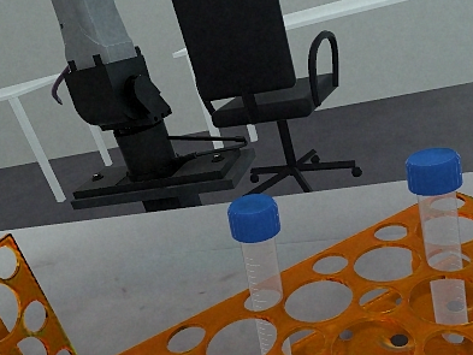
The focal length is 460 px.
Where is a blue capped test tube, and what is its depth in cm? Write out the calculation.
Location: (262, 265)
Opposite edges: (246, 276), (280, 271)
Size in the image = √((280 − 246)² + (276 − 271)²) = 34 px
Real size ≈ 1.5 cm
Depth = focal length × real size / size in the image = 460 × 1.5 / 34 = 20.3 cm
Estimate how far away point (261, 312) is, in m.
0.206
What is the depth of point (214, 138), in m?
0.581
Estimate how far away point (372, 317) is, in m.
0.185
